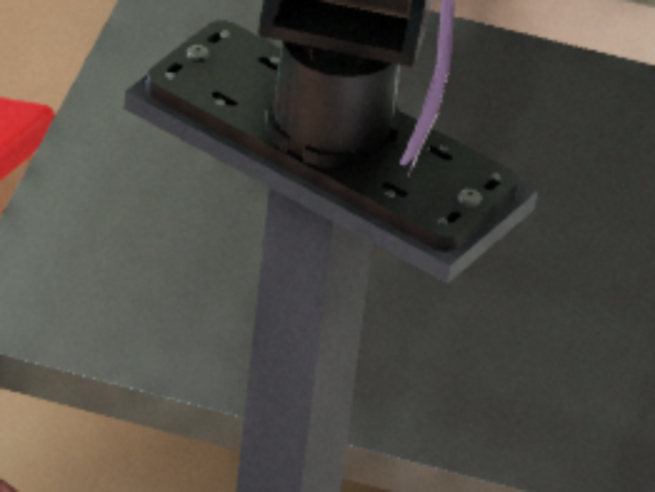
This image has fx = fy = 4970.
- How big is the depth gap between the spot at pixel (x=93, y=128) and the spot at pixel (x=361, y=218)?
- ~82 cm.
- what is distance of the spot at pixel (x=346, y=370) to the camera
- ~271 cm.
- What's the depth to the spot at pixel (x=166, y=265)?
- ~328 cm.
